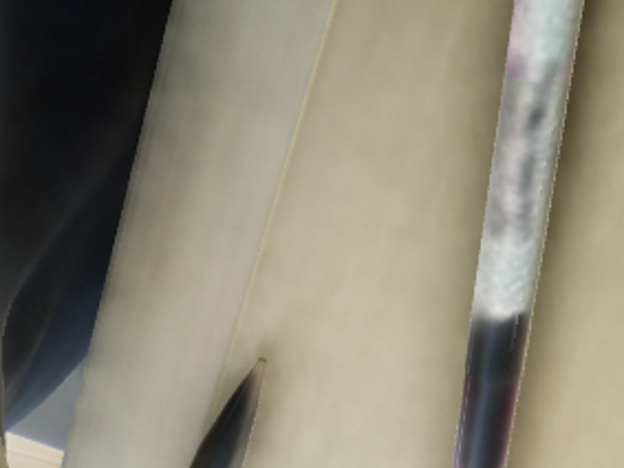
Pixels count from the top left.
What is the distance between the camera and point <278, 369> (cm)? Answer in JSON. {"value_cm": 23.4}
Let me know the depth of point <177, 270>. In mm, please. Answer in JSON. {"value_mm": 230}
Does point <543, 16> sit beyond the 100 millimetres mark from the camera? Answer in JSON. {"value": true}
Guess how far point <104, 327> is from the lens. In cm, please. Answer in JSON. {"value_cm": 24.2}
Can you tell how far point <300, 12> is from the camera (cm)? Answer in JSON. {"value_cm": 20.9}
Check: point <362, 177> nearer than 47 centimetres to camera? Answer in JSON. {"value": true}
